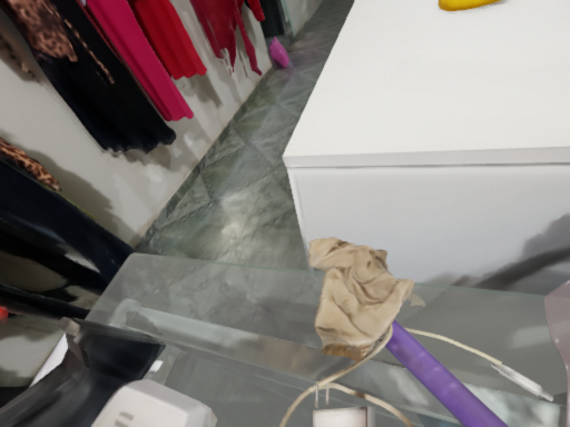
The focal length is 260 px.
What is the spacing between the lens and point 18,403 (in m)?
0.207

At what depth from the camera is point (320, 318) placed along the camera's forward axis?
7.26 inches

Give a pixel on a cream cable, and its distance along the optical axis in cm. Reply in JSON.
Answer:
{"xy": [511, 375], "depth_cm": 18.0}

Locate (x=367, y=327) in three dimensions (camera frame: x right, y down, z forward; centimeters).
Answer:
(6.3, 8.7, 19.6)

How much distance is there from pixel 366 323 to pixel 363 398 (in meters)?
0.059

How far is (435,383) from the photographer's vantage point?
0.175m

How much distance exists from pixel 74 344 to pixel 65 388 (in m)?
0.033

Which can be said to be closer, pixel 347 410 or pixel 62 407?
pixel 347 410

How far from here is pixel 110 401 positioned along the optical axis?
0.683ft

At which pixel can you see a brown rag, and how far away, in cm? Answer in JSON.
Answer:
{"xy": [353, 319], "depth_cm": 19.7}

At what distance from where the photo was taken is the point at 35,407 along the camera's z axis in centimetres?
20.0

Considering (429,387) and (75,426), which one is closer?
(429,387)

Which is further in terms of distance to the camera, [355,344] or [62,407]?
[62,407]

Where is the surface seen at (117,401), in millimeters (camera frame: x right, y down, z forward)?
(-135, 152, 207)

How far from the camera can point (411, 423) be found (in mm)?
181

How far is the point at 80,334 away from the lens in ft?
0.722

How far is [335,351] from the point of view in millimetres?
175

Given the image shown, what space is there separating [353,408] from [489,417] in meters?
0.080

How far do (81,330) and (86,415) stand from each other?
2.89 inches
